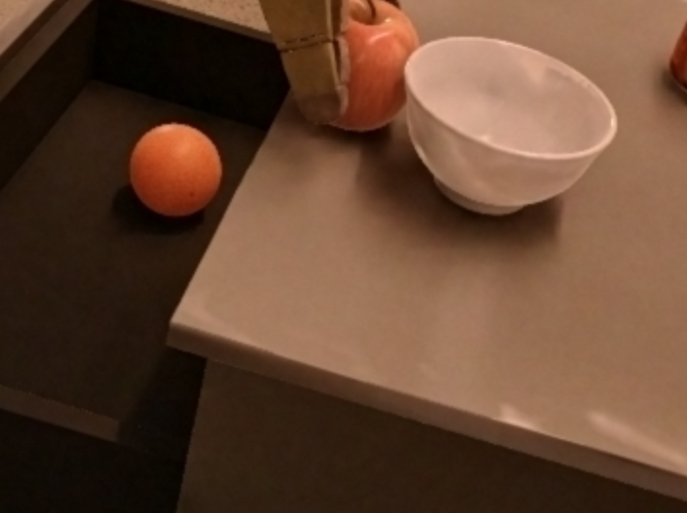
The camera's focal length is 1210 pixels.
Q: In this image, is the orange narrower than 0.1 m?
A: Yes
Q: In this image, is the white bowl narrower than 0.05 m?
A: No
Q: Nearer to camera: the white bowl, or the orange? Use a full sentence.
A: Of the orange and the white bowl, the one nearer the lens is the white bowl.
